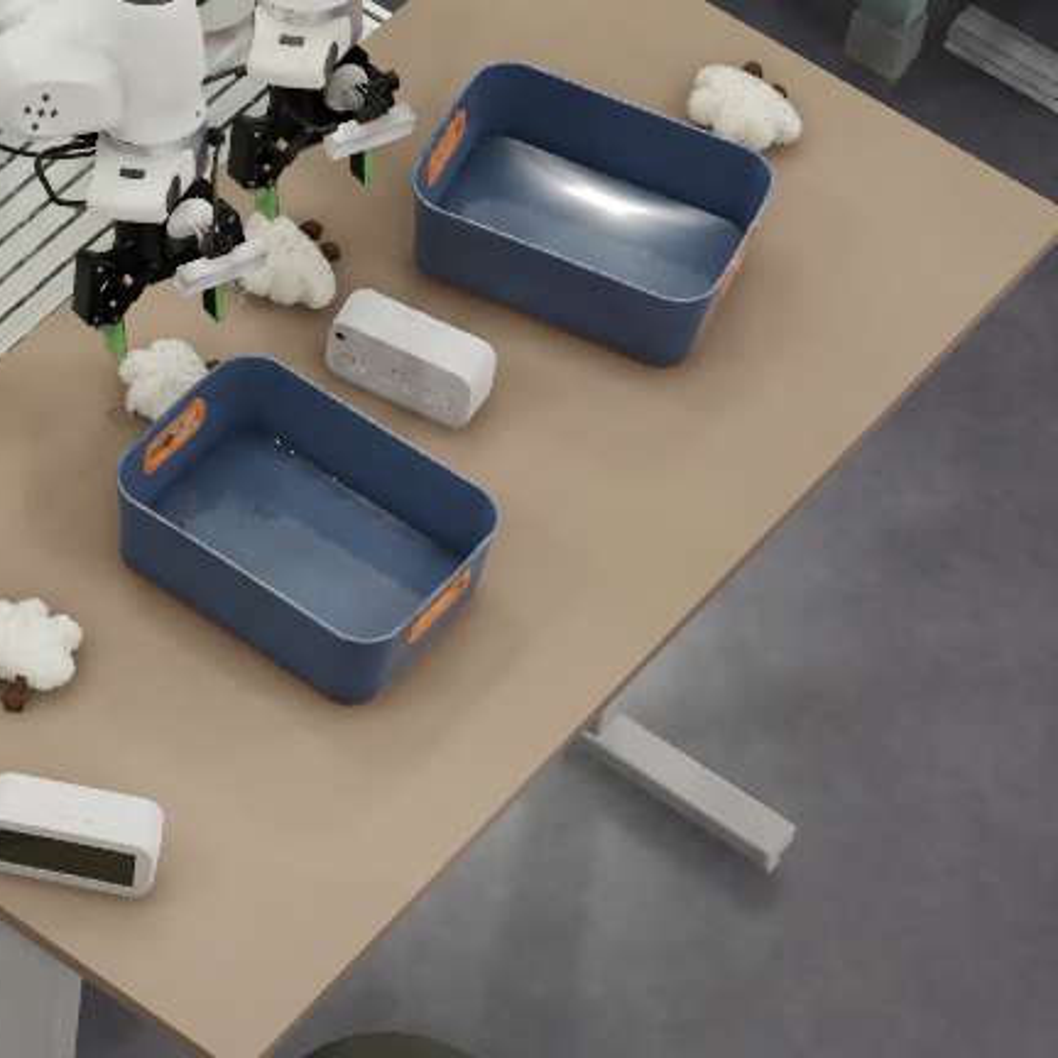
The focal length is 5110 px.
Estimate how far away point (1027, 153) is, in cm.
579.1
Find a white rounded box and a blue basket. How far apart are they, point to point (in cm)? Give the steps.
White rounded box: pixel (427, 368), depth ≈ 425.0 cm
Blue basket: pixel (655, 238), depth ≈ 442.7 cm
Gap across the image ≈ 23.9 cm
Depth gap = 442.7 − 425.0 = 17.7 cm
Straight-line distance = √(gap across the image² + depth gap²) = √(23.9² + 17.7²) = 29.7 cm
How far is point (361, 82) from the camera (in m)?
4.196
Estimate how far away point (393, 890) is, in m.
3.982
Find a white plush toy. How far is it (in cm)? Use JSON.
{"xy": [40, 645], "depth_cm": 406.6}
